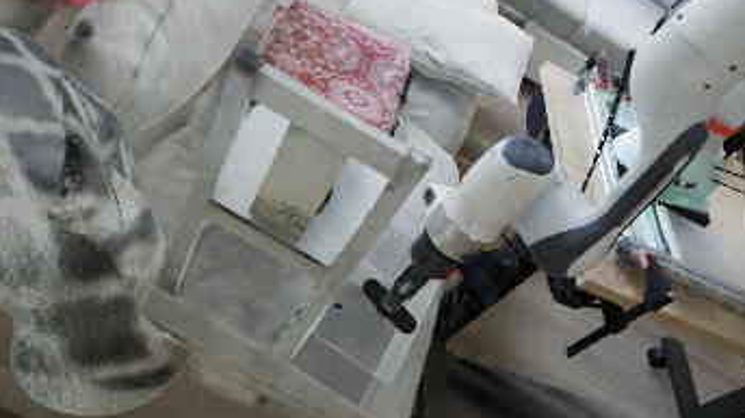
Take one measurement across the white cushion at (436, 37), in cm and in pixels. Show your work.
Physical size ≈ 52.6 cm
Edge pixels: (346, 8), (526, 66)
Apparent size = √((526 − 346)² + (66 − 8)²) = 189 px
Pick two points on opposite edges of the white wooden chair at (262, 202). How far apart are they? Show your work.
Physical size ≈ 26.4 cm
Edge pixels: (199, 166), (361, 260)
Apparent size = √((361 − 199)² + (260 − 166)²) = 187 px
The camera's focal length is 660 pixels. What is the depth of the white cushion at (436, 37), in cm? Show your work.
Depth = focal length × physical size ÷ apparent size = 660 × 52.6 ÷ 189 = 183.7 cm
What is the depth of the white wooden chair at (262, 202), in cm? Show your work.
Depth = focal length × physical size ÷ apparent size = 660 × 26.4 ÷ 187 = 93.2 cm
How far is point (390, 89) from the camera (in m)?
1.588
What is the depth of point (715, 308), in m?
1.200
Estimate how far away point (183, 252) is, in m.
1.084
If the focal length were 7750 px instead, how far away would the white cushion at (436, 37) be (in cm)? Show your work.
Depth = focal length × physical size ÷ apparent size = 7750 × 52.6 ÷ 189 = 2156.9 cm
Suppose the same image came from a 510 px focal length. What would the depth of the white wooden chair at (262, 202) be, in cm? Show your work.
Depth = focal length × physical size ÷ apparent size = 510 × 26.4 ÷ 187 = 72.0 cm
